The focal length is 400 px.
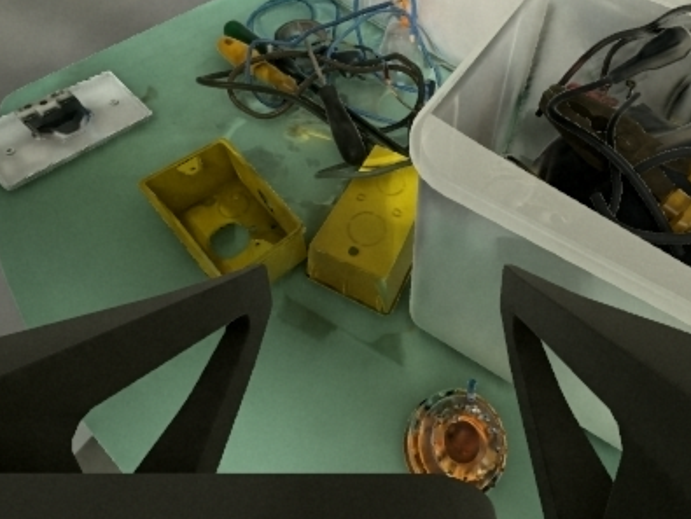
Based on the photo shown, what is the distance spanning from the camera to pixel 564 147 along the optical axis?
0.197m

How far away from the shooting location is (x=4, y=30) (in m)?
0.607

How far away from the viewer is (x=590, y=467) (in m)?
0.077

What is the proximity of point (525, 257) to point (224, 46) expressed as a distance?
0.373m

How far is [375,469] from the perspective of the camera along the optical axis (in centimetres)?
26.1

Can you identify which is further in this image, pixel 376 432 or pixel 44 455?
pixel 376 432

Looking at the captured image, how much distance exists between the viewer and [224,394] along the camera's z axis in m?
0.101

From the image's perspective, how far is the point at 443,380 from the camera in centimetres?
27.5

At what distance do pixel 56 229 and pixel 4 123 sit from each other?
0.427 ft

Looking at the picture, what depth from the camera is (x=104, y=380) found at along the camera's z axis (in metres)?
0.067

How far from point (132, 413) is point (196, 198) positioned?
5.93 inches

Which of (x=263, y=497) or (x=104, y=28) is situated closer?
(x=263, y=497)

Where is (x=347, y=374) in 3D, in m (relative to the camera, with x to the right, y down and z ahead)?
(0.010, 0.070, 0.283)

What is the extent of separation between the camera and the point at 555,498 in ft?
0.248

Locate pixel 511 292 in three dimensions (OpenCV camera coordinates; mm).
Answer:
(44, 7, 95)

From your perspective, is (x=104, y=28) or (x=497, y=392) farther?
(x=104, y=28)

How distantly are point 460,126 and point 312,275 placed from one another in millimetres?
157
